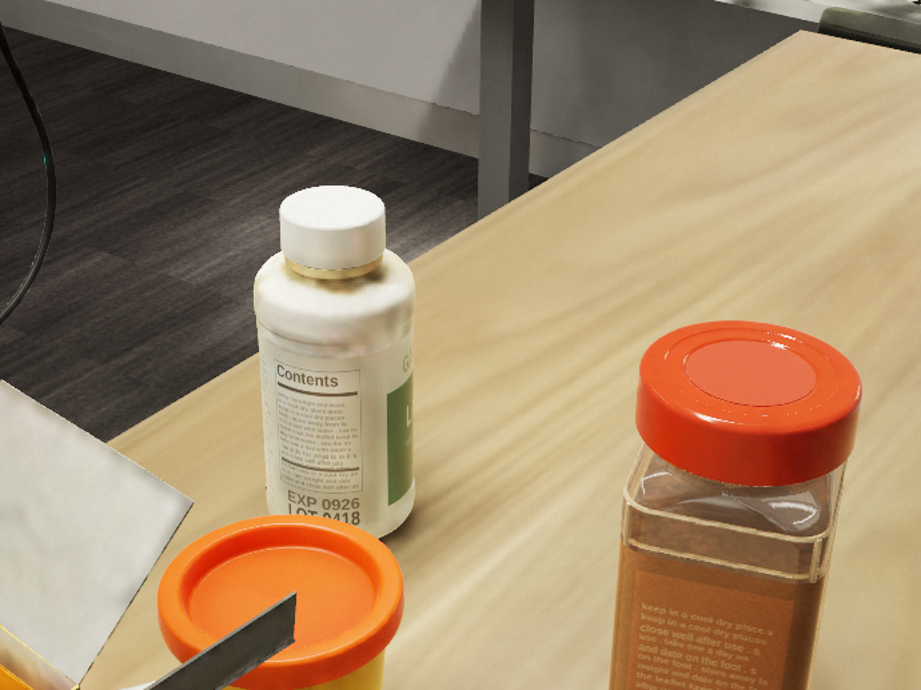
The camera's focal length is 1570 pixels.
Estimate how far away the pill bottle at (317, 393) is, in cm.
42.3
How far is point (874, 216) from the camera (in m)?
0.64
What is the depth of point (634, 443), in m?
0.48
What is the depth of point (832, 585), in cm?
42.6
